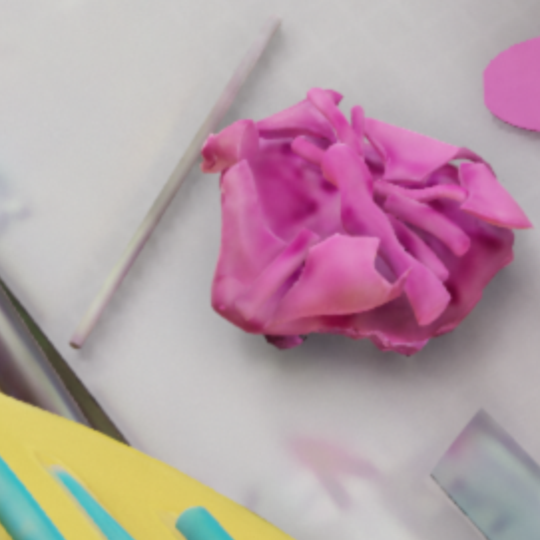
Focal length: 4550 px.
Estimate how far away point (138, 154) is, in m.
0.999
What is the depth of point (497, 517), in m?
0.937
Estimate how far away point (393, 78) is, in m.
1.005
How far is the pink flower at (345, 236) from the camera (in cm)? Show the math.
Actual size: about 6.0 cm
Opposite edges: (219, 182), (481, 295)
Size in the image = sqrt((481 - 219)^2 + (295 - 182)^2) = 285 px
Distance from the camera = focal length * actual size / size in the image = 4550 * 6.0 / 285 = 95.8 cm
